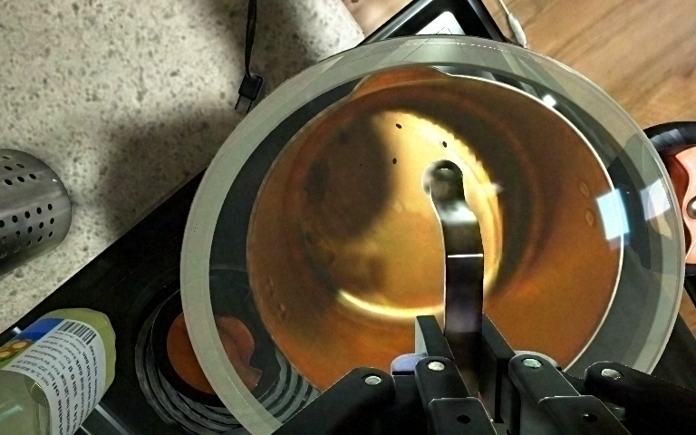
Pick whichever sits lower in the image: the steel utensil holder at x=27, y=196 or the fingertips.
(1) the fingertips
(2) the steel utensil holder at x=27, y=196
(1) the fingertips
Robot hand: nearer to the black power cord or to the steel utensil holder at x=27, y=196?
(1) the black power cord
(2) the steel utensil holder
(1) the black power cord
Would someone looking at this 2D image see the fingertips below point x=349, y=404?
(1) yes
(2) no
(2) no
